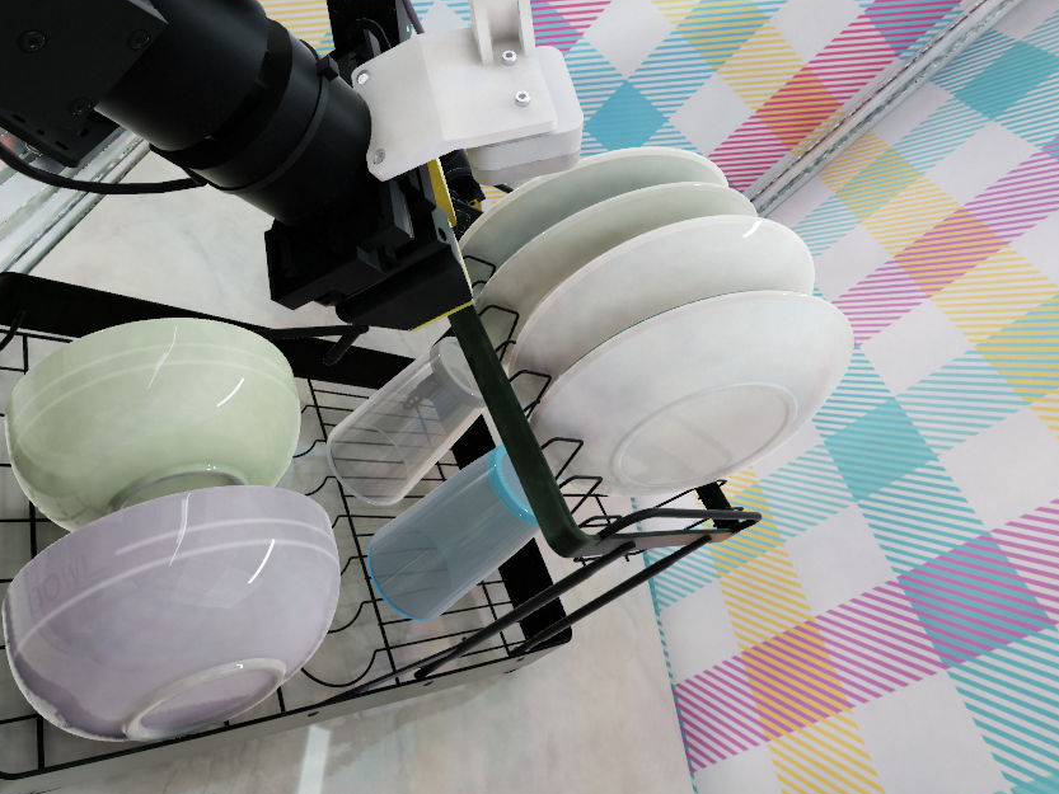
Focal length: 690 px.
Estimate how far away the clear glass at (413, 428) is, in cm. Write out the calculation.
Physical size ≈ 7.4 cm
Opposite edges: (380, 388), (439, 459)
Size in the image = √((439 − 380)² + (459 − 388)²) = 92 px
Distance from the camera = focal length × physical size / size in the image = 690 × 7.4 / 92 = 55.5 cm
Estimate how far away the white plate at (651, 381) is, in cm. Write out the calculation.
Physical size ≈ 15.7 cm
Opposite edges: (583, 445), (849, 322)
Size in the image = √((849 − 583)² + (445 − 322)²) = 293 px
Distance from the camera = focal length × physical size / size in the image = 690 × 15.7 / 293 = 37.0 cm
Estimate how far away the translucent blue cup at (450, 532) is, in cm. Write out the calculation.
Physical size ≈ 7.4 cm
Opposite edges: (424, 496), (484, 578)
Size in the image = √((484 − 424)² + (578 − 496)²) = 102 px
Distance from the camera = focal length × physical size / size in the image = 690 × 7.4 / 102 = 50.1 cm
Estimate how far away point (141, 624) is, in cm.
28.3
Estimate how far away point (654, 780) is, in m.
0.63
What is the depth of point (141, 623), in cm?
28.3
